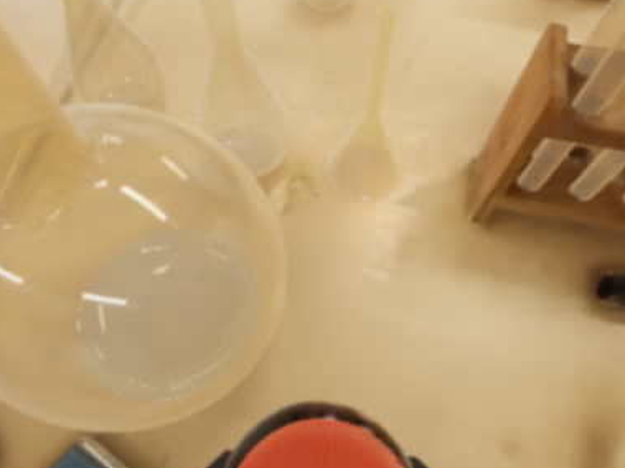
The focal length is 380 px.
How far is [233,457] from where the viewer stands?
0.08 meters

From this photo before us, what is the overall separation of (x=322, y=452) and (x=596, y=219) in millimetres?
221

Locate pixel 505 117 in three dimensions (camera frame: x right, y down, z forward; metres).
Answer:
(0.105, -0.060, 0.223)

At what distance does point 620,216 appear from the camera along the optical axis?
20.5 centimetres

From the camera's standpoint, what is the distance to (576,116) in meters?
0.17

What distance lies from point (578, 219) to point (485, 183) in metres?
0.05

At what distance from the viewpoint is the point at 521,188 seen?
0.22 meters

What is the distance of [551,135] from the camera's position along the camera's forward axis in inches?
6.98

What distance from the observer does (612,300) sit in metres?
0.20

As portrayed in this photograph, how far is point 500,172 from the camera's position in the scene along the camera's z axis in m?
0.20

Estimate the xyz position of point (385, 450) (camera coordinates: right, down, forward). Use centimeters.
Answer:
(1.1, 3.2, 5.2)

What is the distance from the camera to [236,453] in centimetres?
7.8
